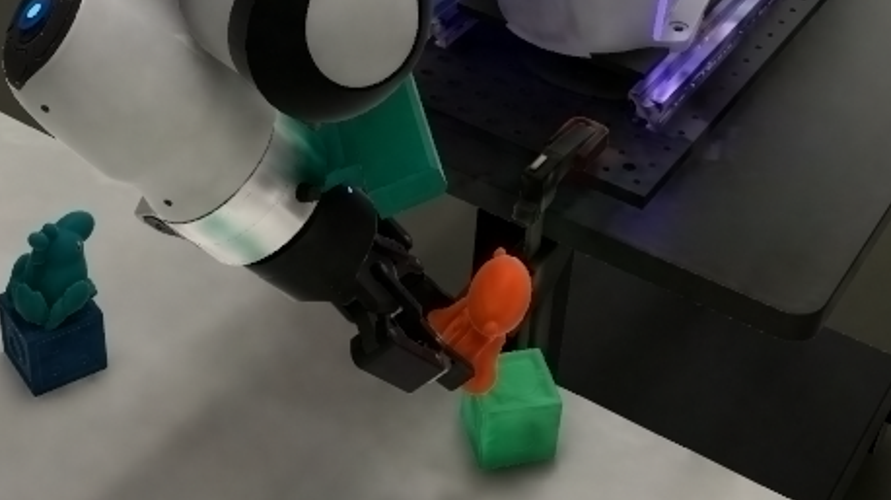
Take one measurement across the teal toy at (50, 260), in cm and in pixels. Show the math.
Physical span ≈ 7.5 cm
Endpoints: (49, 222), (52, 330)
Apparent span = √((52 − 49)² + (330 − 222)²) = 108 px
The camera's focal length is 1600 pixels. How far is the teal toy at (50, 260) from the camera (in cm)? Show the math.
Depth = focal length × physical span / apparent span = 1600 × 7.5 / 108 = 111.1 cm
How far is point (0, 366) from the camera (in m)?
1.11
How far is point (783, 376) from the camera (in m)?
1.96
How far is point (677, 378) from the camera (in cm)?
193.6
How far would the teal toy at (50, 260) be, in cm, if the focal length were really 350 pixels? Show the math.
Depth = focal length × physical span / apparent span = 350 × 7.5 / 108 = 24.3 cm
